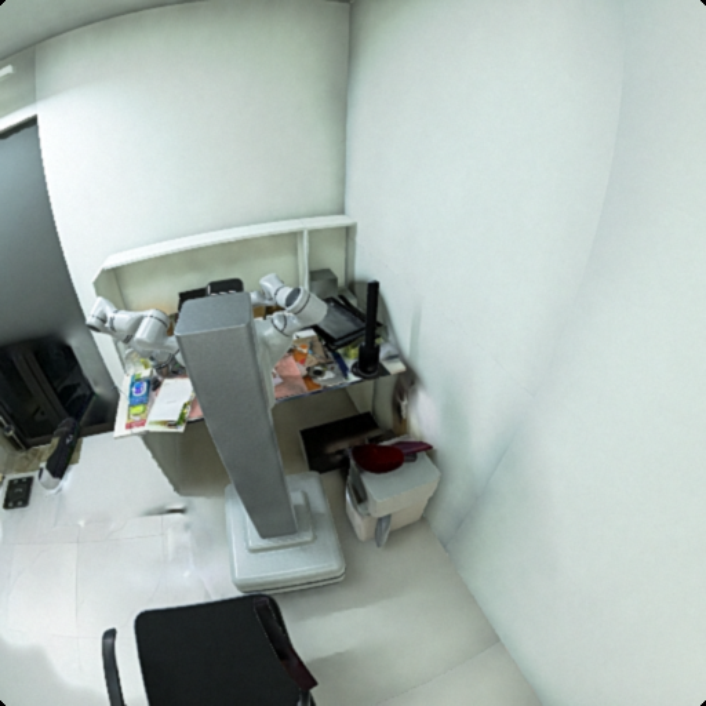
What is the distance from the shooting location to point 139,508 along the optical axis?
162.8cm

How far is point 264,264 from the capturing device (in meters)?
1.850

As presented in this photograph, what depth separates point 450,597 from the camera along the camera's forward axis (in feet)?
4.382

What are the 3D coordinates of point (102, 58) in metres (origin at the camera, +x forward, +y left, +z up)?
(0.854, 1.182, 1.391)

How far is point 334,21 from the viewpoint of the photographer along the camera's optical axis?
1.165 m

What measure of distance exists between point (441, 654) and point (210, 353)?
161.2 cm

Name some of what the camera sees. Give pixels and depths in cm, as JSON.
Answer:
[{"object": "white bin", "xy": [381, 498], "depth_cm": 127.4}, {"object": "blue wet wipes pack", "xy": [141, 397], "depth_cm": 133.8}, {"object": "white rectangular panel", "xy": [167, 417], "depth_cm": 126.3}]

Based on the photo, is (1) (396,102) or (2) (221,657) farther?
(1) (396,102)

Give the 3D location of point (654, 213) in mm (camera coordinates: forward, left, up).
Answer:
(428, -571, 265)

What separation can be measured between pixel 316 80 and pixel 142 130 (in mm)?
908

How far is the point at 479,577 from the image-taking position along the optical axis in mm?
1265

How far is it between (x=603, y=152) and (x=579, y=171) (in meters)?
0.078

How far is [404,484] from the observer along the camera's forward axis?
132.6 centimetres

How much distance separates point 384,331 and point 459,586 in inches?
54.76

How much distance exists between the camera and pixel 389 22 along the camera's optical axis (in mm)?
932

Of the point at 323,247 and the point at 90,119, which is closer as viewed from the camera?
the point at 90,119

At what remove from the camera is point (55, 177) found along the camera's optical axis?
1.085 m
